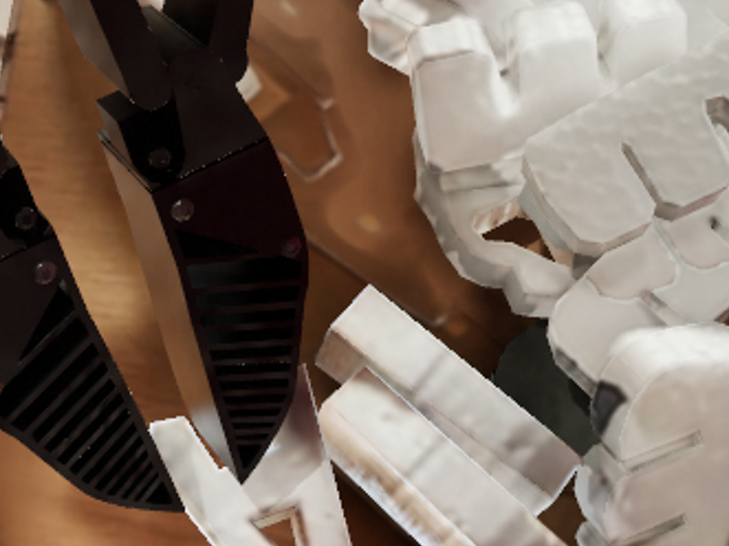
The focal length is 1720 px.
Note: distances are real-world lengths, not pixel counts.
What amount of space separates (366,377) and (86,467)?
3.62 inches

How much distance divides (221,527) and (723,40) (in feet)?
0.491

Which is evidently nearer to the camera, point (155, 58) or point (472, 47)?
point (155, 58)

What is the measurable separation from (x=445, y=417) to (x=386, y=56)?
0.101 meters

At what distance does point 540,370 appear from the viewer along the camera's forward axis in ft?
1.342

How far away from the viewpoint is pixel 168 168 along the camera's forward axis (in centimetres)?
28.2

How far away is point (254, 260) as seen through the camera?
30.3 cm

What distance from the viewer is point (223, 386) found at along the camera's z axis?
0.988 feet

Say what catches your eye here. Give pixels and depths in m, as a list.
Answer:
- white block letter (421, 500): 0.367 m

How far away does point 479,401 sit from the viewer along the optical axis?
37.7cm

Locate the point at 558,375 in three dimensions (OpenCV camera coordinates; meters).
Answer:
(0.045, 0.024, 0.409)

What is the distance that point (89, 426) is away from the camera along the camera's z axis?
11.58 inches

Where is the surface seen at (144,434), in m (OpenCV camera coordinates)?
(-0.038, 0.028, 0.297)

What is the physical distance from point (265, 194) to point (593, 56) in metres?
0.124

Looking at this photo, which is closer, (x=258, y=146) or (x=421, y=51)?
(x=258, y=146)

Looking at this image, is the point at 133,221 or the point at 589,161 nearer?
the point at 133,221

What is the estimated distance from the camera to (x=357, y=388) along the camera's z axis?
0.371 m

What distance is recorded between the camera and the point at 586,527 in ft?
1.277
